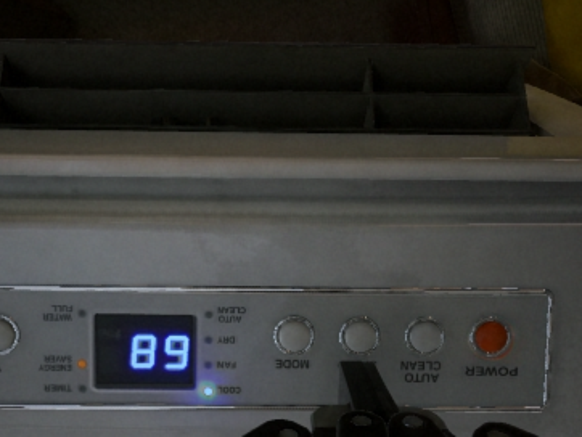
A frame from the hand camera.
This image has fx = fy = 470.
With respect to the fingers, the point at (401, 140) is located on the right.
The in-plane displacement between the gripper axis and the point at (36, 155) amounts to 122 millimetres left and 80 millimetres up.
The alignment correction needed for the point at (286, 211) in the end effector's frame is 22 millimetres left and 57 millimetres up.
Moving straight along its axis, the tool tip reaches the level of the point at (401, 140) after 52 millimetres.
To face the point at (401, 140) head-on, the arm should shift in its camera frame up.
